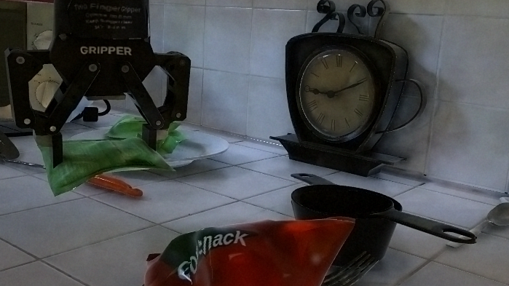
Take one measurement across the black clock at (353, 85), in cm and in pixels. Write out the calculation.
Actual size ≈ 23.5 cm
Endpoints: (339, 170), (368, 2)
Apparent size = √((368 − 339)² + (170 − 2)²) = 170 px
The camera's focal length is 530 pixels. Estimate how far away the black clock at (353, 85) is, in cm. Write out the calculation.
Distance = focal length × actual size / apparent size = 530 × 23.5 / 170 = 73.3 cm
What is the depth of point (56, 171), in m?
0.43
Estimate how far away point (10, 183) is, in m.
0.58
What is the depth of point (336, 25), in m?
0.79
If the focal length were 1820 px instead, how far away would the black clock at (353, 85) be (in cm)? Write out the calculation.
Distance = focal length × actual size / apparent size = 1820 × 23.5 / 170 = 251.6 cm
